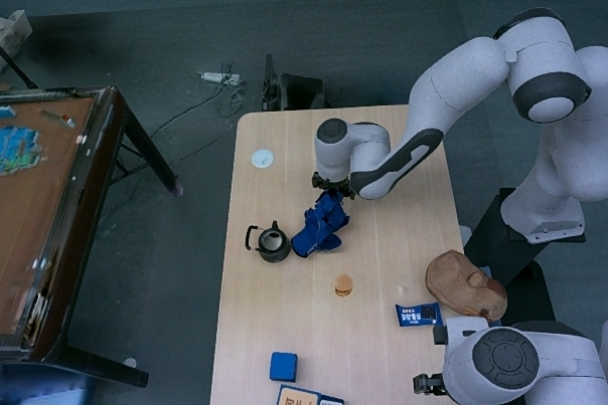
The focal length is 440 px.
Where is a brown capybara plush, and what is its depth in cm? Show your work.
Location: (478, 294)
Endpoints: (451, 308), (481, 269)
Apparent size = sqrt((481 - 451)^2 + (308 - 269)^2) = 49 px
True size ≈ 12.8 cm
Depth = focal length * true size / apparent size = 440 * 12.8 / 49 = 114.9 cm
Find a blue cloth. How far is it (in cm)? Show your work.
Location: (324, 210)
Endpoints: (309, 254), (340, 193)
Apparent size = sqrt((340 - 309)^2 + (254 - 193)^2) = 68 px
True size ≈ 19.7 cm
Depth = focal length * true size / apparent size = 440 * 19.7 / 68 = 127.5 cm
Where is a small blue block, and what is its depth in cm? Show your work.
Location: (285, 370)
Endpoints: (282, 381), (284, 352)
Apparent size = sqrt((284 - 282)^2 + (381 - 352)^2) = 29 px
True size ≈ 6.9 cm
Depth = focal length * true size / apparent size = 440 * 6.9 / 29 = 104.7 cm
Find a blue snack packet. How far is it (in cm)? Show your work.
Location: (428, 311)
Endpoints: (397, 315), (440, 313)
Apparent size = sqrt((440 - 397)^2 + (315 - 313)^2) = 43 px
True size ≈ 11.5 cm
Depth = focal length * true size / apparent size = 440 * 11.5 / 43 = 117.7 cm
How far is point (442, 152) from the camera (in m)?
1.42
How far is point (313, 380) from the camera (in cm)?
111.4
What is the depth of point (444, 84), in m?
0.79
